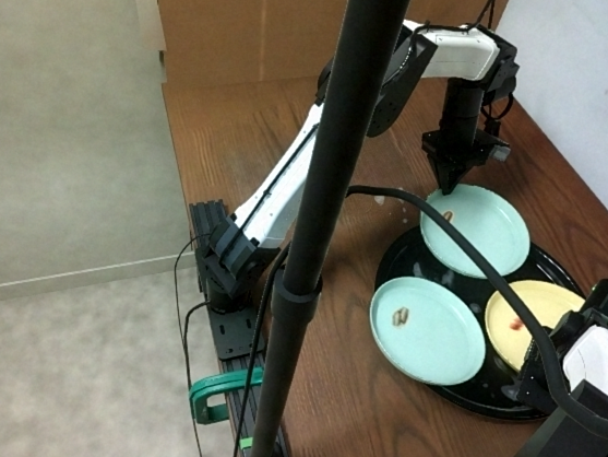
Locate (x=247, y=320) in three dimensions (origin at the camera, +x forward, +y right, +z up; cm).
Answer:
(77.7, -8.5, -13.8)

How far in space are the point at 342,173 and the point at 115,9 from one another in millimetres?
933

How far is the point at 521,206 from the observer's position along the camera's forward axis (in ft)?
3.39

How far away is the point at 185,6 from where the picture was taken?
995mm

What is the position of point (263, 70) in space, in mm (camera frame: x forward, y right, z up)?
(1165, -91, 355)

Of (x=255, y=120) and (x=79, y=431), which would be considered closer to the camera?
(x=255, y=120)

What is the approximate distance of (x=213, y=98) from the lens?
3.699 ft

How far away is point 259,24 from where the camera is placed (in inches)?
42.27

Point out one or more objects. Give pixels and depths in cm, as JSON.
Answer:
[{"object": "mint green plate", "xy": [448, 343], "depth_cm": 81.1}]

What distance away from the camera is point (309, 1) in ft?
3.50

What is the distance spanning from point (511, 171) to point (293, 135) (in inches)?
18.03

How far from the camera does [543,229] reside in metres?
1.00

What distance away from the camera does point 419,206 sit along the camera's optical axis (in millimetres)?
232

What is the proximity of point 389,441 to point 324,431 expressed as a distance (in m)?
0.09

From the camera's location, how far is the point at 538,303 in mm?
861

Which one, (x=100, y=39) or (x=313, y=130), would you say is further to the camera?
(x=100, y=39)

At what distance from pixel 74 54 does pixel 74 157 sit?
0.29 metres

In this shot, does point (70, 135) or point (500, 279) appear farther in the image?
point (70, 135)
